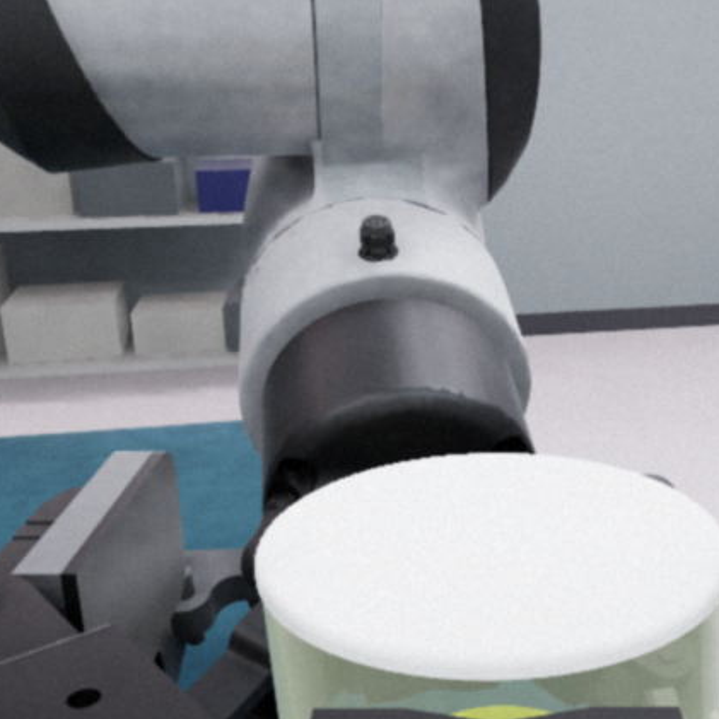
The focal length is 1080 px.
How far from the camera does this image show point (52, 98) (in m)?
0.321

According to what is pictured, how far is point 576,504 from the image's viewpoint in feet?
0.565

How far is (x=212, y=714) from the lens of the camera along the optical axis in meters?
0.222

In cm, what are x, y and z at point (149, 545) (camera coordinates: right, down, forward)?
(-2.6, 2.4, 13.8)

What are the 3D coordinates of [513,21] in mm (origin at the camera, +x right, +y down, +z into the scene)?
(47, -101, 328)

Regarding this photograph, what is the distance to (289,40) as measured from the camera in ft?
1.035

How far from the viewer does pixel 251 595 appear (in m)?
0.268

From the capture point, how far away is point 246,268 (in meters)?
0.394

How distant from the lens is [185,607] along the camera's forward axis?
0.257 metres

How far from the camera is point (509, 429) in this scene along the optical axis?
0.902 feet

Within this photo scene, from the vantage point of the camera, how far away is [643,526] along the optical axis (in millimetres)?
162
